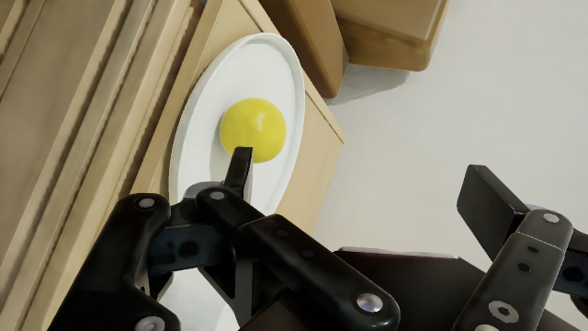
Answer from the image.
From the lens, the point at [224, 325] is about 39.8 cm away.
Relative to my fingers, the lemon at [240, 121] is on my left.
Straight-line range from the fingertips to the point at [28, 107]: 36.3 cm.
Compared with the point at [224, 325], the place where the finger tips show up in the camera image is higher.
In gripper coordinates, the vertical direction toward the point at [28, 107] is down.
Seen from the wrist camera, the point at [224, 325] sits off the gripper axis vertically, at 24.1 cm down.
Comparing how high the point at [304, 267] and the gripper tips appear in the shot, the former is lower.
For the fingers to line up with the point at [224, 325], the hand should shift 9.5 cm left.
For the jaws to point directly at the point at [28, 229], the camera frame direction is down.
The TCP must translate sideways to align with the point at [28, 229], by 27.0 cm left.
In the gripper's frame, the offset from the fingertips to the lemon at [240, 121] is 7.8 cm left, 5.4 cm down and 20.4 cm forward.
